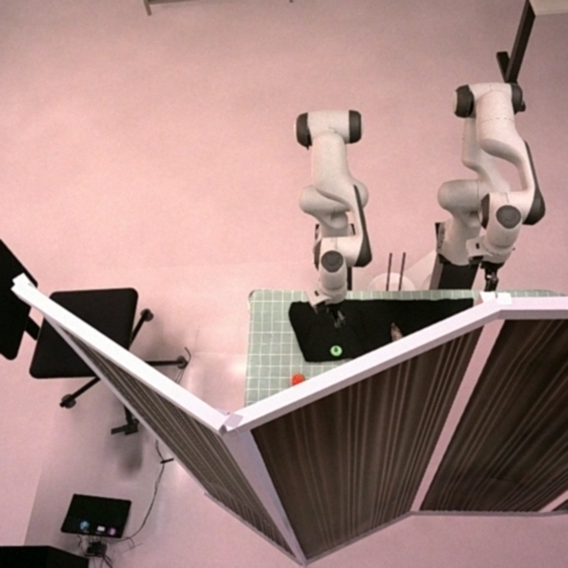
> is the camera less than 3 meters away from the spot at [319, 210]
yes
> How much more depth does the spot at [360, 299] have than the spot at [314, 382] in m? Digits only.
1.30
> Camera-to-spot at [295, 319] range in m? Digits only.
2.16
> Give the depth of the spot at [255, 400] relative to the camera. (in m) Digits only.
2.00
